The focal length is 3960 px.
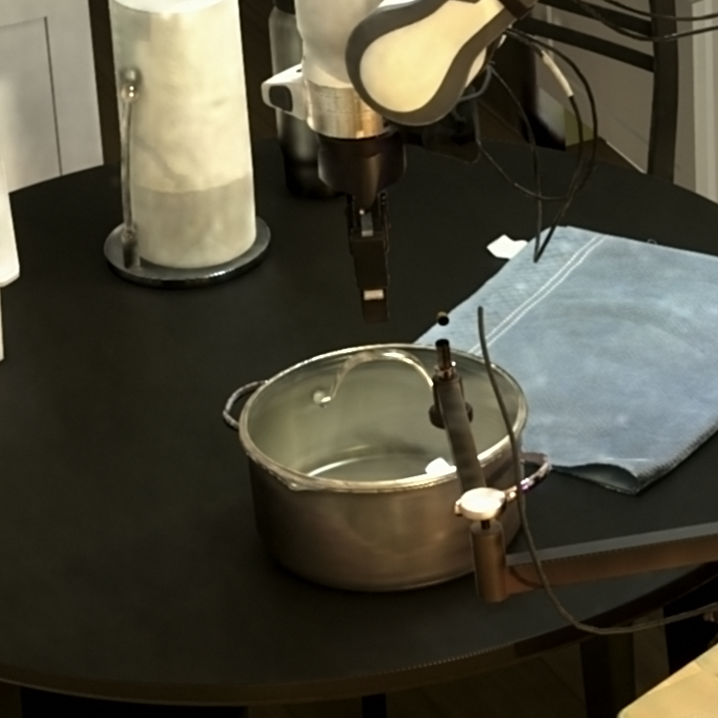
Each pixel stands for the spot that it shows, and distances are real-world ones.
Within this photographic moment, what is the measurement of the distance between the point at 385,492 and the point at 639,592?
0.774 ft

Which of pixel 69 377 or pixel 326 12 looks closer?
pixel 326 12

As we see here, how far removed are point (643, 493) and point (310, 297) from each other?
1.687 ft

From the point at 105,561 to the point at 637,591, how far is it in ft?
1.560

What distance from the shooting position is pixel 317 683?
331.5 centimetres

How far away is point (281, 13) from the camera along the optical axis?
4.017m

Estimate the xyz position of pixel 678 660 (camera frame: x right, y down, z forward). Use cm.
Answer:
(28.9, 27.2, 357.6)

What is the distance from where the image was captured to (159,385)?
148.73 inches

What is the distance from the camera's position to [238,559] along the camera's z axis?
3.491 meters

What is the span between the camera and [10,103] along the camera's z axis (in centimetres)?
496.6

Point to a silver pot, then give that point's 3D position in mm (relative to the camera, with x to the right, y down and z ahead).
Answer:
(313,539), at (-39, 155, 3413)

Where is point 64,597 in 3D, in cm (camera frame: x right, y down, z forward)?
(-25.7, 20.8, 345.7)

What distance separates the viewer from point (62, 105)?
498.9 centimetres

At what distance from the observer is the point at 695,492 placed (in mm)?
3534

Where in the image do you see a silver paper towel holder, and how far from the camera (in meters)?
(130,270), 3.962 meters

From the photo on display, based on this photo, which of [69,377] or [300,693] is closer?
[300,693]

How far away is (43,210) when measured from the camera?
4126 millimetres

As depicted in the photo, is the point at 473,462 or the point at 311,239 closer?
the point at 473,462

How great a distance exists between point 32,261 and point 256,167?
28.9 centimetres
